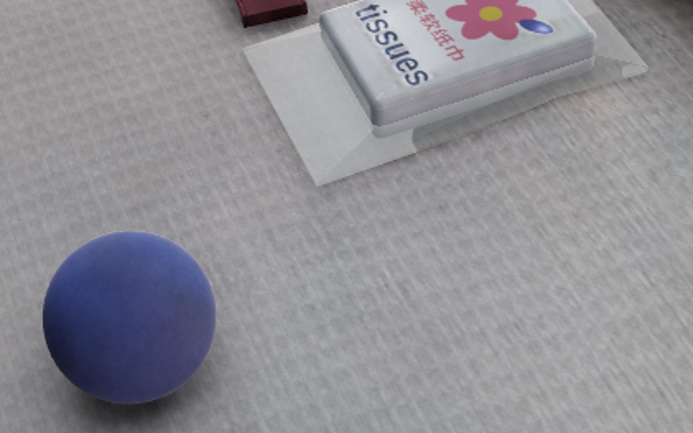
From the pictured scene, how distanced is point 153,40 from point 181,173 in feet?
0.30

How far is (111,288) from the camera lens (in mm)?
500

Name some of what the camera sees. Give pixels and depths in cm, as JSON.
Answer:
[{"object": "white packet", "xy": [356, 73], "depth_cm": 62.7}]

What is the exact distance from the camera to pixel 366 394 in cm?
53.7

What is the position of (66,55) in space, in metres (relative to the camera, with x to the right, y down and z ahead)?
(-0.129, -0.074, 0.678)

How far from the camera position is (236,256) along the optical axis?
58.7cm

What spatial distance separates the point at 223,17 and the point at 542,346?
241 mm

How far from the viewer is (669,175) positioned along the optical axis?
60.2 centimetres

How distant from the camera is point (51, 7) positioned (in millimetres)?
704

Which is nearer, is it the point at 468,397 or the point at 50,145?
the point at 468,397

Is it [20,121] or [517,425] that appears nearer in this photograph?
[517,425]

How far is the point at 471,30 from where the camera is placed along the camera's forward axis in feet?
2.10

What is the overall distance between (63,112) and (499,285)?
0.21 metres

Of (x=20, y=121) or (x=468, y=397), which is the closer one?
(x=468, y=397)

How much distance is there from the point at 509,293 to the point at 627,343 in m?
0.05

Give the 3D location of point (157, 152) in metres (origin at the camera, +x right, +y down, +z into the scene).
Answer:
(-0.081, -0.028, 0.632)

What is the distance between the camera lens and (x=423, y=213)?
0.60m

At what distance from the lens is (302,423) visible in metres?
0.53
